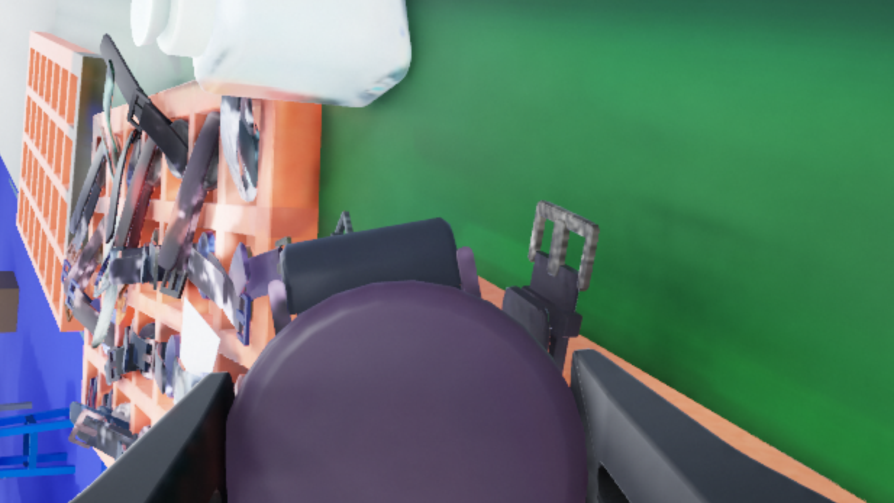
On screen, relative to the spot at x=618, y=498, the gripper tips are higher.
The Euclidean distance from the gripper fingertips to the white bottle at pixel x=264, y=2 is 0.269 metres.
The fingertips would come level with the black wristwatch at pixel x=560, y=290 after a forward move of 0.109 metres.
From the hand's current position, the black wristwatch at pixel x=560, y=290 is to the right.
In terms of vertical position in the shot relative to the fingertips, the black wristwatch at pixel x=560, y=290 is further up.
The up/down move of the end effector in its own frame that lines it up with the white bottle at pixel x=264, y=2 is 0.021 metres down.
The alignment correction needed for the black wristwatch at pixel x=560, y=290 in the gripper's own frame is 0.049 metres right and 0.060 metres down.
